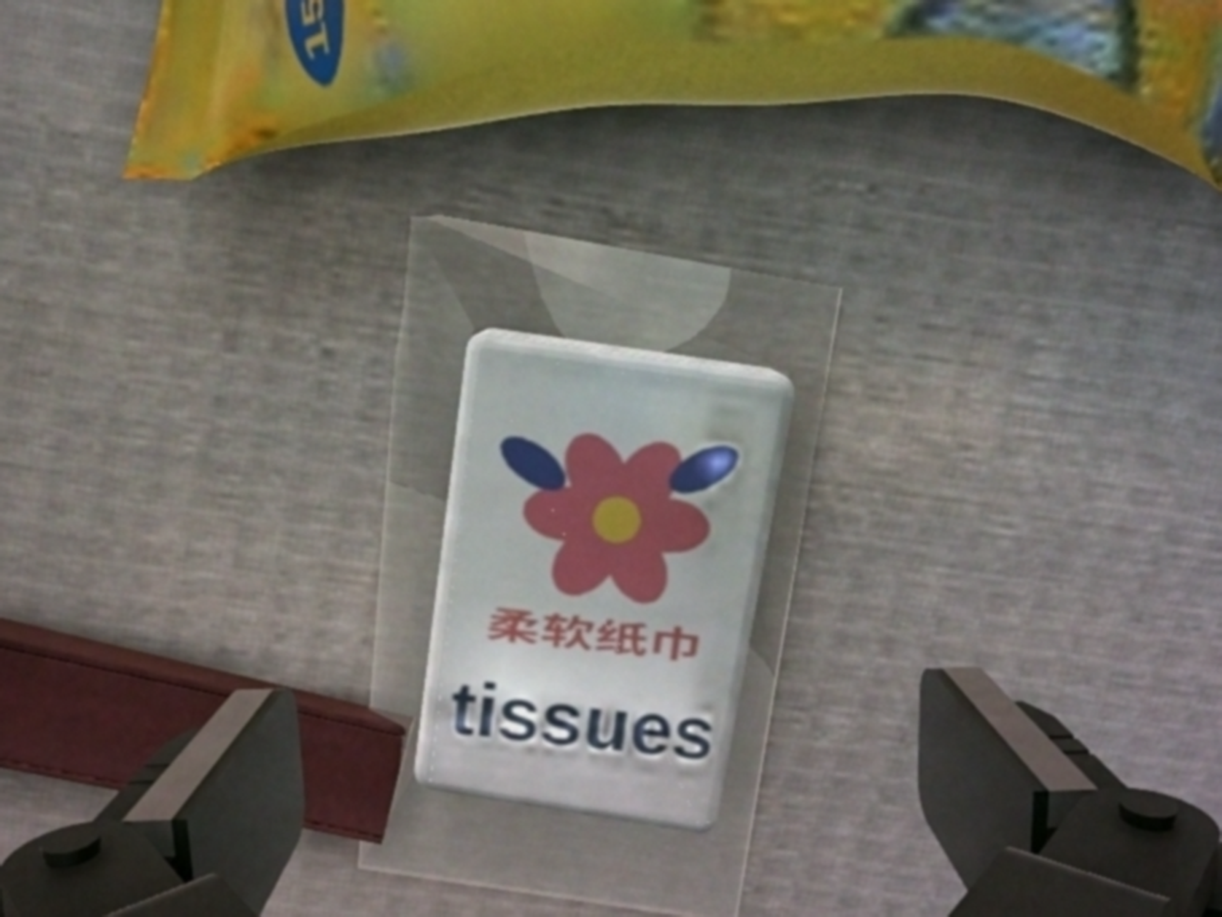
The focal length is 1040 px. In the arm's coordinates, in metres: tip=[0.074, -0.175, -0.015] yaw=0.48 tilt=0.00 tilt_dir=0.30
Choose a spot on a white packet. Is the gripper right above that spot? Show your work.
White packet: pixel (560, 585)
Where the gripper would land: (604, 574)
Error right in the picture ≈ -0.010 m
Error up in the picture ≈ -0.002 m
Picture right, in the arm's axes = (cos(yaw), sin(yaw)) = (cos(0.48), sin(0.48)) = (0.887, 0.462)
Picture up, in the arm's axes = (-sin(yaw), cos(yaw)) = (-0.462, 0.887)
Move = error right × picture right + error up × picture up = -0.010 × (0.887, 0.462) + (-0.002) × (-0.462, 0.887) = (-0.008, -0.006) m
Target = tip + move = (0.074, -0.175) + (-0.008, -0.006) = (0.066, -0.181) m
Distance to move = √((-0.008)² + (-0.006)²) = 0.010 m
Lined up (within 0.02 m)? 0.010 < 0.02, so yes
